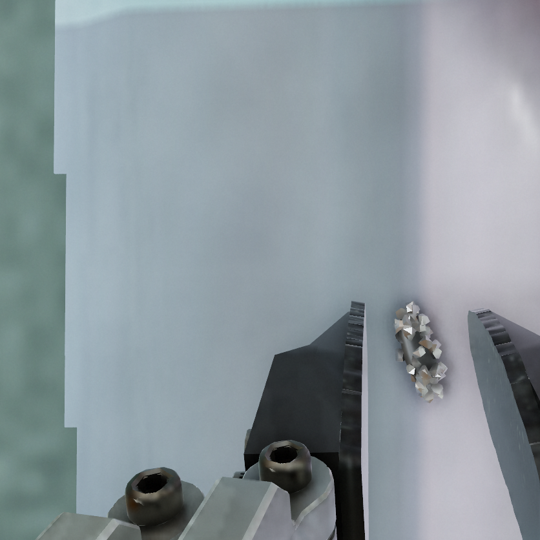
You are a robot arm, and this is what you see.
point (183,54) horizontal side vs hand:
Left.
sideways and up-down fingertip shift to the small silver ornament:
Right: 0.1 in; down: 0.6 in.
TCP aim correction toward point (393,183):
Left: 0.1 in; up: 0.8 in.
distance from camera to the small silver ornament:
6.4 in.
forward TCP travel left to point (183,54):
1.9 in.
point (413,296) forward distance from tips along the approach axis:
1.2 in.
